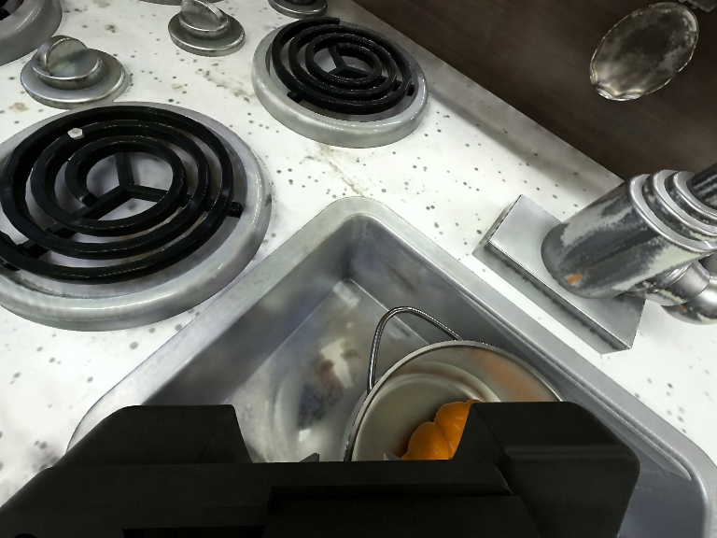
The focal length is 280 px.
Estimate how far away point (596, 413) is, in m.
0.15
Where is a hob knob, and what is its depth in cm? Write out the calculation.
Location: (80, 72)
Endpoints: (52, 87), (85, 44)
Size in the image = √((85 - 52)² + (87 - 44)²) = 54 px
Actual size ≈ 3.4 cm
Depth = focal length · actual size / size in the image = 280 · 3.4 / 54 = 17.6 cm
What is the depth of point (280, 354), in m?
0.19
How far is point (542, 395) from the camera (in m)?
0.15
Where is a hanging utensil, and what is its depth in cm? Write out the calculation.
Location: (658, 59)
Endpoints: (616, 23), (671, 78)
Size in the image = √((671 - 616)² + (78 - 23)²) = 78 px
Actual size ≈ 4.0 cm
Depth = focal length · actual size / size in the image = 280 · 4.0 / 78 = 14.4 cm
